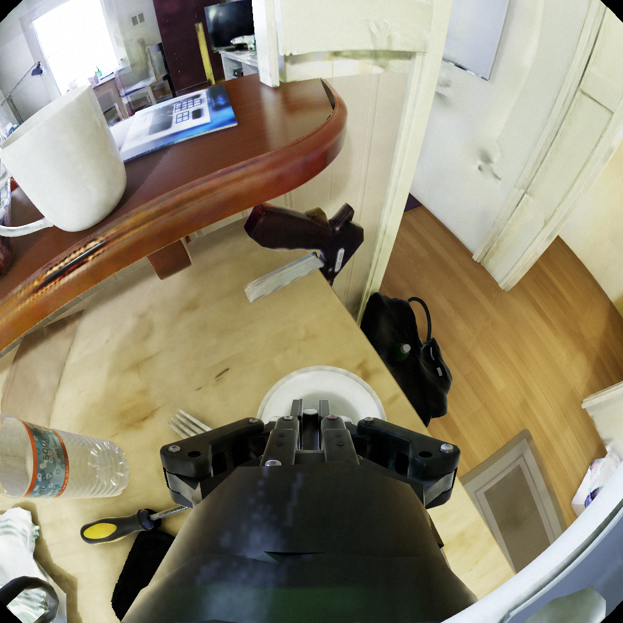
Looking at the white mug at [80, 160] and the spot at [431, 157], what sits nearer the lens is the white mug at [80, 160].
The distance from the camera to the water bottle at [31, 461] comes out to 11.4 centimetres.
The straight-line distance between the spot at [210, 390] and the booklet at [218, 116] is 28.8 centimetres.
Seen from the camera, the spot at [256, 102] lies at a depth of 27.1 centimetres.
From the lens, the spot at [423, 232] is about 160.6 centimetres away.
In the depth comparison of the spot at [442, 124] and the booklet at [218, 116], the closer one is the booklet at [218, 116].
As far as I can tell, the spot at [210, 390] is 28.1 centimetres from the camera.
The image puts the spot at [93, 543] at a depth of 17.3 centimetres.
